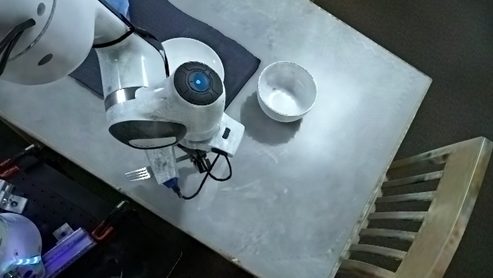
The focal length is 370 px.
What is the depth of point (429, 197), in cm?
97.3
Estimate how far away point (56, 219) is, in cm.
82.0
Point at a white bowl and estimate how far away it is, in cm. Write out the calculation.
Pixel: (282, 96)
Endpoints: (256, 91), (317, 91)
Apparent span = 317 − 256 = 61 px
True span ≈ 15.5 cm
Distance from the camera = focal length × true span / apparent span = 370 × 15.5 / 61 = 94.0 cm
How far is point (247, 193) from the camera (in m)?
0.902
